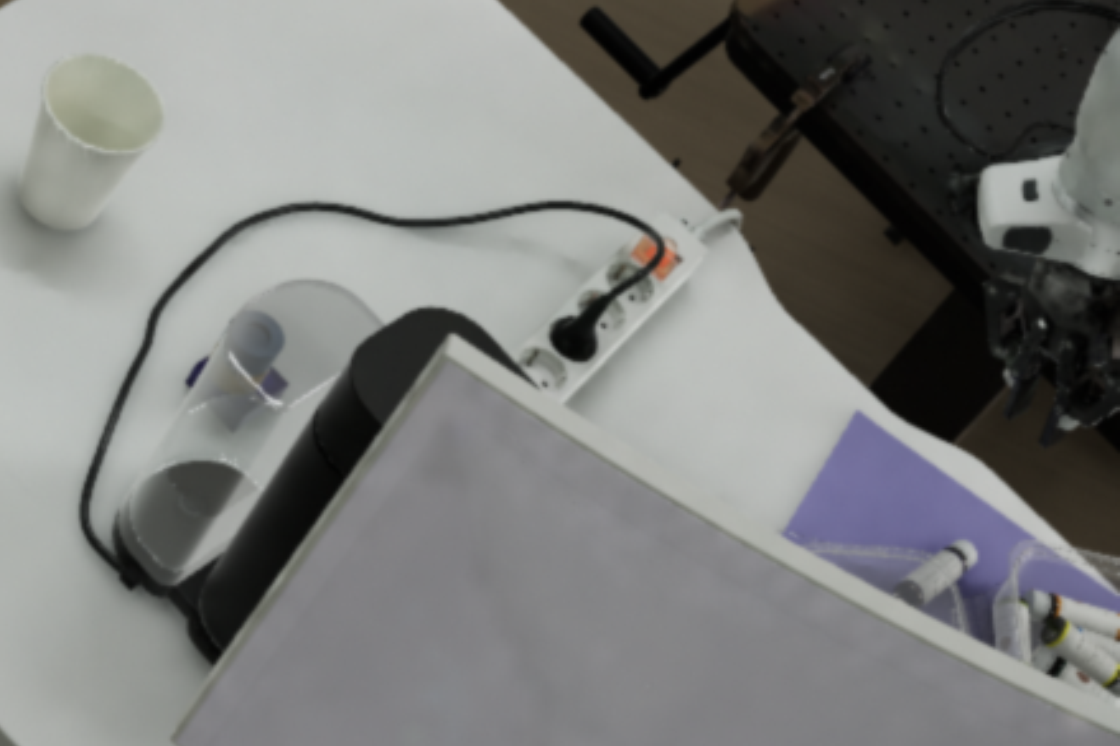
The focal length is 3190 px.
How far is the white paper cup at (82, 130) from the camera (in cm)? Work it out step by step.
Physical size ≈ 12.7 cm
Endpoints: (23, 204), (134, 66)
Apparent size = √((134 − 23)² + (204 − 66)²) = 177 px
Distance from the camera = focal length × physical size / apparent size = 3190 × 12.7 / 177 = 228.9 cm
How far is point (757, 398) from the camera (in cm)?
240.7
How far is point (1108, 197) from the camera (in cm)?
206.4
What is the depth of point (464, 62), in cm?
250.0
